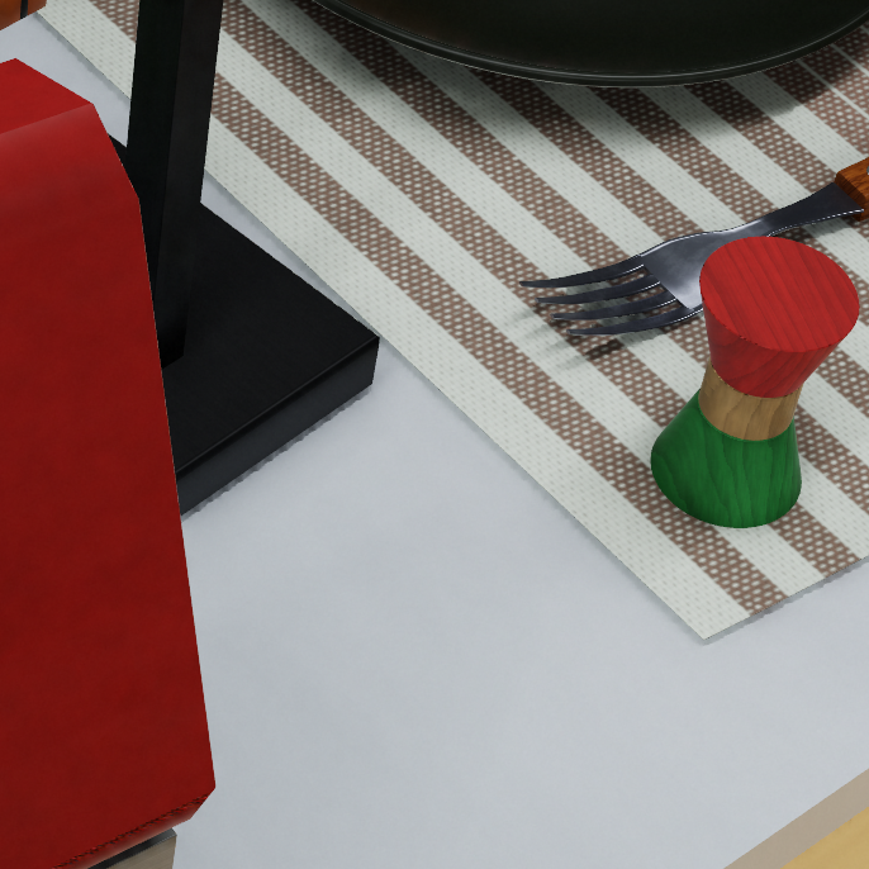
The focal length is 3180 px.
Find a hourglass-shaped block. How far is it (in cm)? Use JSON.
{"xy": [773, 308], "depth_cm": 69.2}
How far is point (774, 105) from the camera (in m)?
0.830
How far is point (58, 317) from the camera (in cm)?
46.0
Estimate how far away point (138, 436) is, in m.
0.477
